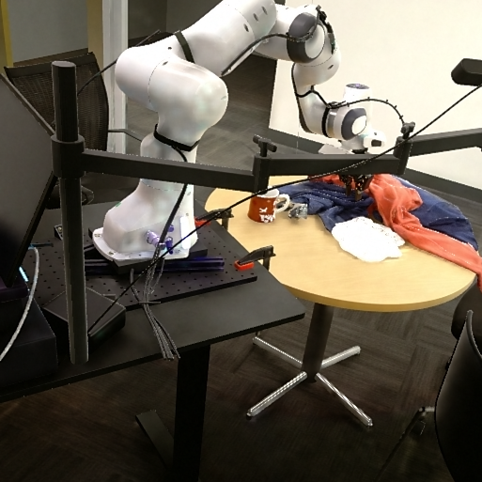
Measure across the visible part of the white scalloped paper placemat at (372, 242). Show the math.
Physical size ≈ 22.7 cm
Edges: (334, 226), (401, 254)
Size in the image = √((401 − 334)² + (254 − 226)²) = 73 px
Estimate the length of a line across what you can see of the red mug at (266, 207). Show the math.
Physical size ≈ 14.4 cm
Edges: (247, 215), (289, 199)
Size in the image = √((289 − 247)² + (215 − 199)²) = 45 px
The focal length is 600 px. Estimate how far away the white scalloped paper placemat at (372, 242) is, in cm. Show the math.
Distance = focal length × physical size / size in the image = 600 × 22.7 / 73 = 186.6 cm
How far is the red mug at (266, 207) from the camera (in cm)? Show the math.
Distance = focal length × physical size / size in the image = 600 × 14.4 / 45 = 192.0 cm
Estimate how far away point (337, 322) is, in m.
2.753
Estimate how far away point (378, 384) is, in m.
2.434
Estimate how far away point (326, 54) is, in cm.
141.7
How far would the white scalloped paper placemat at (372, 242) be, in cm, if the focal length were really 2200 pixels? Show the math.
Distance = focal length × physical size / size in the image = 2200 × 22.7 / 73 = 684.1 cm
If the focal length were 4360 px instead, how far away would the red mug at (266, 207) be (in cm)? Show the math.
Distance = focal length × physical size / size in the image = 4360 × 14.4 / 45 = 1395.2 cm
